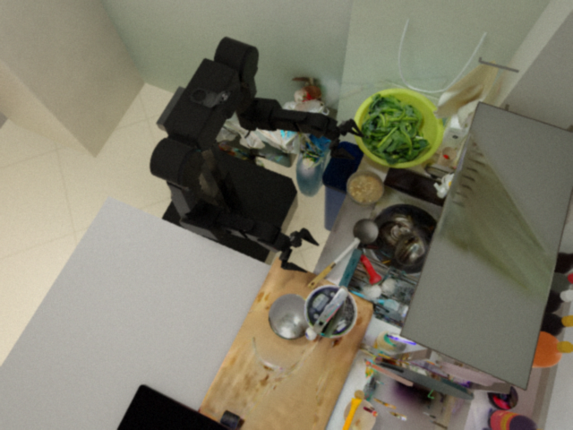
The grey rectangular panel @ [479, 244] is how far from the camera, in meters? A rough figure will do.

1.1

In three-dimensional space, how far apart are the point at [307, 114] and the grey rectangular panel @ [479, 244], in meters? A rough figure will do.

0.8

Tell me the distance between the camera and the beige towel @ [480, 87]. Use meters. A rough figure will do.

1.4

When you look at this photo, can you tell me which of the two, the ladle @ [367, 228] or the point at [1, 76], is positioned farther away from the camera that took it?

point at [1, 76]

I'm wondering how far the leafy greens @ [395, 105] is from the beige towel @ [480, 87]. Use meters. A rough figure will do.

0.4

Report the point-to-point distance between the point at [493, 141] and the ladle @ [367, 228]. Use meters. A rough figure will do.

0.6

